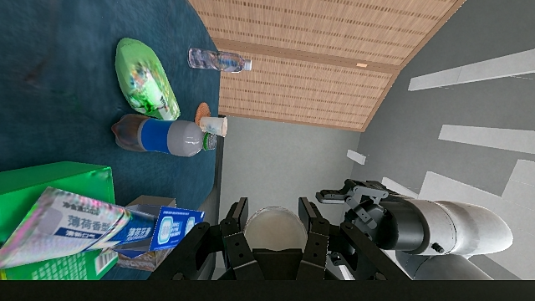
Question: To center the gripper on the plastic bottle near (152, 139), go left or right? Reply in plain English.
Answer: To center on the plastic bottle near (152, 139), the arm must translate left.

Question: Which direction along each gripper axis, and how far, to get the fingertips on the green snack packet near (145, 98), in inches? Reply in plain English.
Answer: The TCP reaches the green snack packet near (145, 98) after a tool-frame translation of 7.9 inches to the left, 4.5 inches up and 5.2 inches forward.

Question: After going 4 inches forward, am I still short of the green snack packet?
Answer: yes

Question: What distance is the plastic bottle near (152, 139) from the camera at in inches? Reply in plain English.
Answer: The z-distance from the camera to the plastic bottle near (152, 139) is 10.5 inches.

